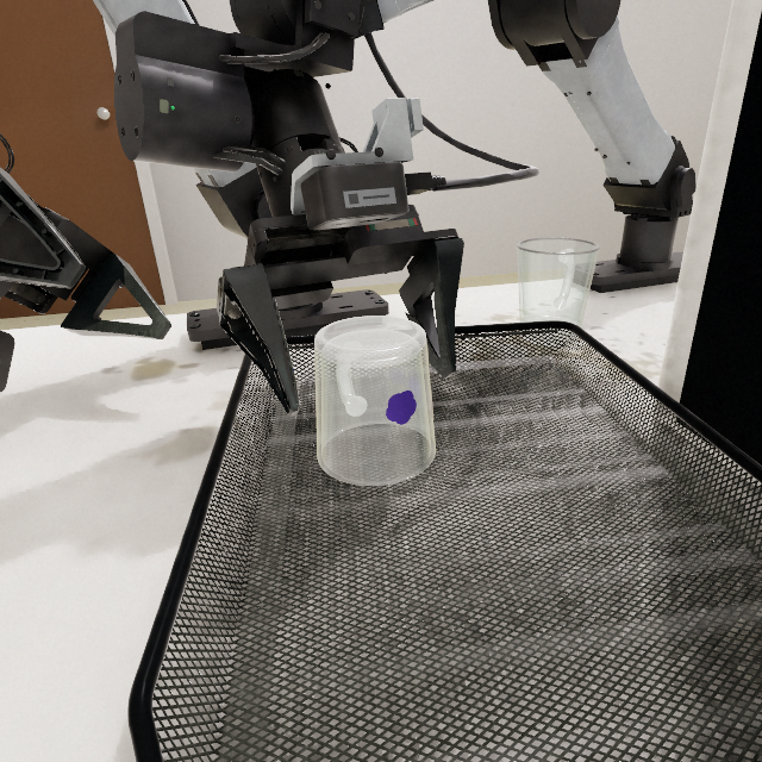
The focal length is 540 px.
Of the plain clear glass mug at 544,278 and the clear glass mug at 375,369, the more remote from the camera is the plain clear glass mug.
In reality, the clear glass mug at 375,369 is 0.065 metres wide.
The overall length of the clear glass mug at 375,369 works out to 0.100 metres.
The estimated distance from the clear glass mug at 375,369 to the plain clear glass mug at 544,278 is 0.252 metres.
